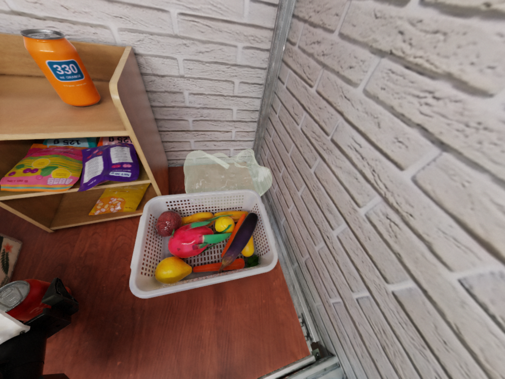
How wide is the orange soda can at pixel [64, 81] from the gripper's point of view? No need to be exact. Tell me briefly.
That'd be about 0.07 m.
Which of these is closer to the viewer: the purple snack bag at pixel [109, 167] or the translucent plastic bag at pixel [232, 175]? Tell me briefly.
That's the purple snack bag.
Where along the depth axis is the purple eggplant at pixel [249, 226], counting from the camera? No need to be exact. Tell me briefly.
0.49 m from the camera.
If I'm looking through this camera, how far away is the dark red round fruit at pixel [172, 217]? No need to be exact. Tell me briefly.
Somewhere near 0.48 m.
